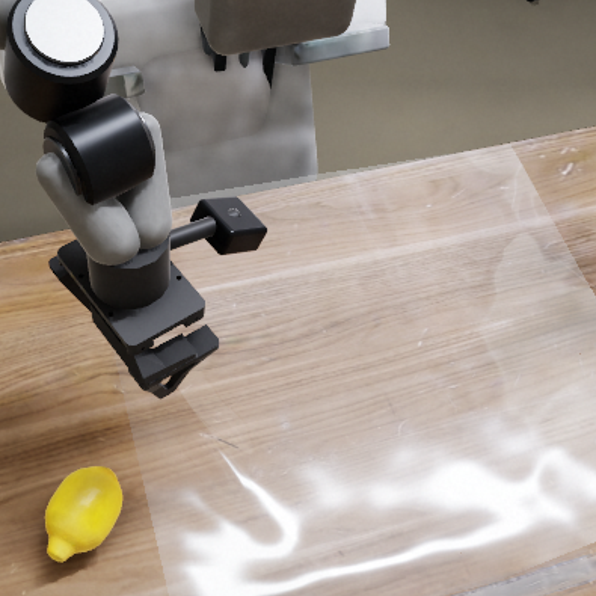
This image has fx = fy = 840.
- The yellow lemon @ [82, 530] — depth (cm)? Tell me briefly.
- I'd estimate 64.5 centimeters.
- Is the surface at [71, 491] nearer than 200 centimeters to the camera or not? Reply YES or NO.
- YES
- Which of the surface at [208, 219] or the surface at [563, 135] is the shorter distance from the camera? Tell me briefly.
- Should be the surface at [208, 219].
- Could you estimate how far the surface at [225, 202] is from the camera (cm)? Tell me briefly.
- Maybe 62.9 centimeters.
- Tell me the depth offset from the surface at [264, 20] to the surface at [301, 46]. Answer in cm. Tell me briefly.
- The gap is 15.8 centimeters.
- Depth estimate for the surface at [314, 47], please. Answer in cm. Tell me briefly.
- I'd estimate 109.0 centimeters.
